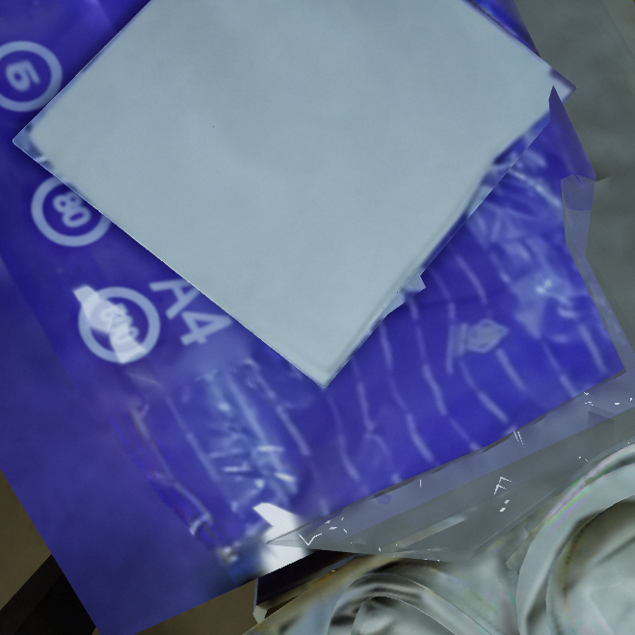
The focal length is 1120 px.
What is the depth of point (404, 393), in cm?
58.8
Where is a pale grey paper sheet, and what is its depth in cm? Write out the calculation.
Location: (330, 167)
Edge pixels: (150, 0), (450, 238)
Apparent size = sqrt((450 - 150)^2 + (238 - 0)^2) = 383 px
True size: about 19.5 cm
Distance = focal length * true size / apparent size = 1120 * 19.5 / 383 = 57.0 cm
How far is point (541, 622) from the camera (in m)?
0.548
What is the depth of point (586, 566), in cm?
59.0
